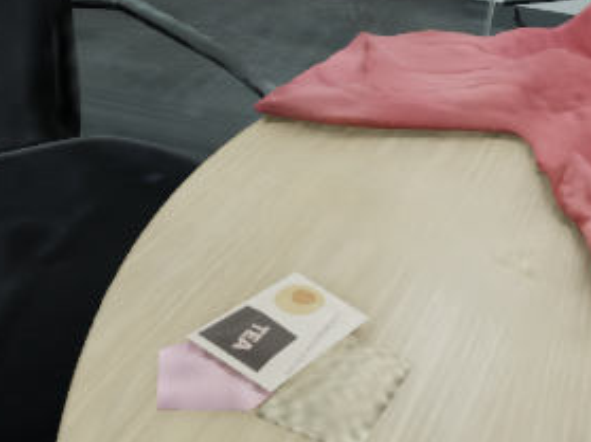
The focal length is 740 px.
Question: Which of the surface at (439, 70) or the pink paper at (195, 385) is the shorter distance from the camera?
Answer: pink paper at (195, 385)

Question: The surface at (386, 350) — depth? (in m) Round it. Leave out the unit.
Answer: 0.34

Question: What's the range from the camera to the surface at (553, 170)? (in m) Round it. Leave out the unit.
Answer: 0.45

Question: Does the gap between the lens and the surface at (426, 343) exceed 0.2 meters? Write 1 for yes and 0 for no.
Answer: 1

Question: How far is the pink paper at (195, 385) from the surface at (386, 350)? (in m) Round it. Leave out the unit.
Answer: 0.09

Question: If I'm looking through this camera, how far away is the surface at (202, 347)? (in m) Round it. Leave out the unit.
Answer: 0.34

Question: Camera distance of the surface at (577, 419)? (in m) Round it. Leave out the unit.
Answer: 0.30

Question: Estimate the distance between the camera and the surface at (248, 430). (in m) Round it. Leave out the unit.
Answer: 0.30

